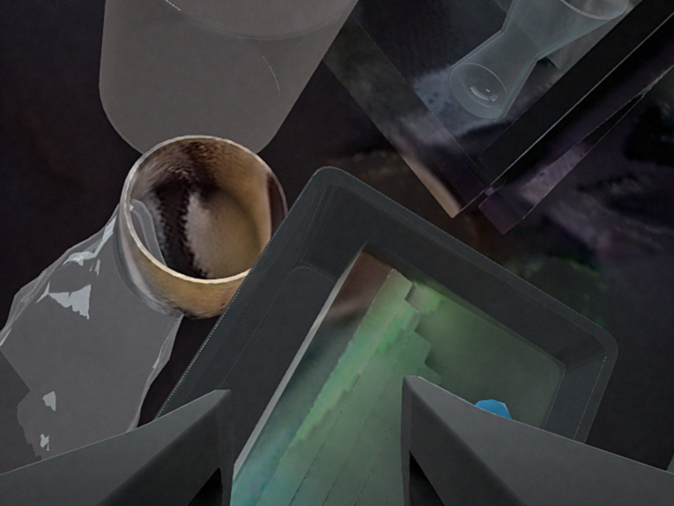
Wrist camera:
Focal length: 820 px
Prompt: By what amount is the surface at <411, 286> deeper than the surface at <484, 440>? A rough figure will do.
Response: By about 23 cm.

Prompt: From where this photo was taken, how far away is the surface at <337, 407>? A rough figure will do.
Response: The camera is 28 cm from the surface at <337, 407>.

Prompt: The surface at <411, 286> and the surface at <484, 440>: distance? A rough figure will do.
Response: ~23 cm

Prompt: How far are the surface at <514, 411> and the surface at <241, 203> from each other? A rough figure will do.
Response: The distance is about 14 cm.

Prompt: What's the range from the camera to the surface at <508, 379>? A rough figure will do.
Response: Depth: 32 cm.

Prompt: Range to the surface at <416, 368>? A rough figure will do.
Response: The surface at <416, 368> sits about 30 cm away.

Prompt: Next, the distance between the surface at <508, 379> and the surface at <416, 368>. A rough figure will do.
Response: Straight line: 4 cm.

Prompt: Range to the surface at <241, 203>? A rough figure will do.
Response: Roughly 33 cm.

